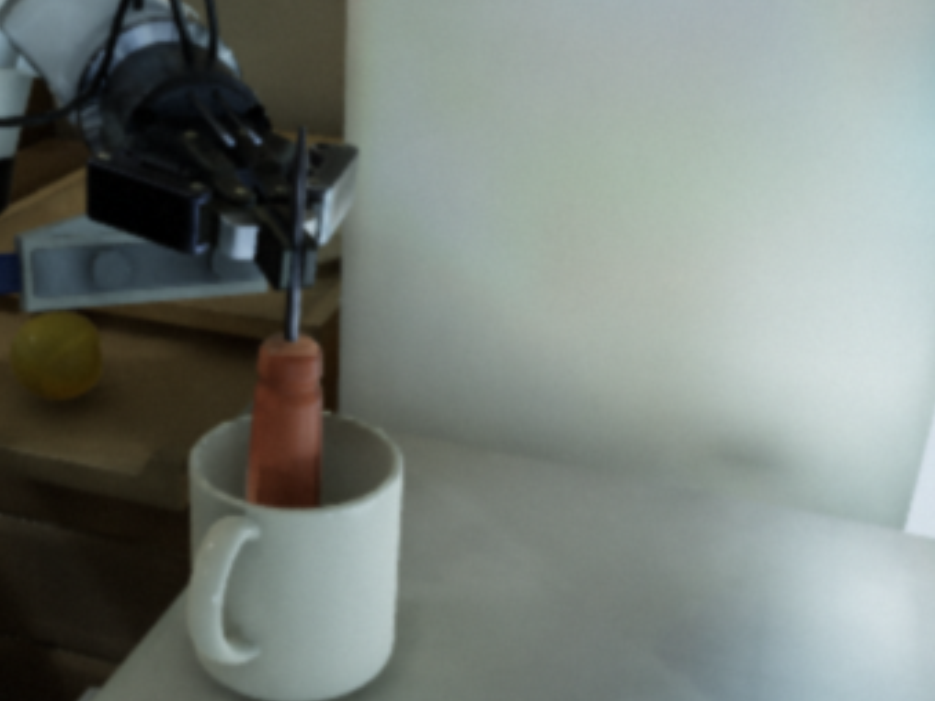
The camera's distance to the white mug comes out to 52.0 centimetres.
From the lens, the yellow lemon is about 95.0 centimetres away.
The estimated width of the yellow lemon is 6.7 centimetres.
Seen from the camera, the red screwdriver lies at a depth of 53.1 centimetres.
